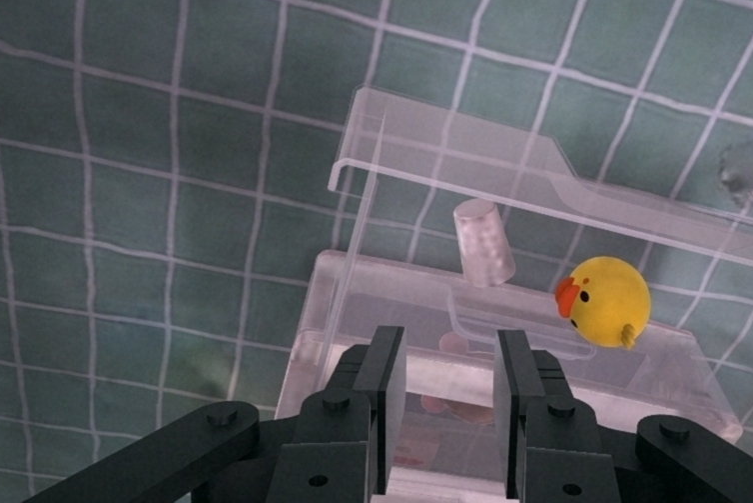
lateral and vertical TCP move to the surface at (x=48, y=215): 7.8 in to the left; 0.3 in up
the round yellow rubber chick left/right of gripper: right
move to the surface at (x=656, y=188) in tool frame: 3.9 in to the right; 0.8 in up; 6.6 in forward
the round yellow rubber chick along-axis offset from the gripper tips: 2.8 in
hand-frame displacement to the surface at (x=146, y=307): 6.5 in to the left; 1.8 in down; 7.1 in forward
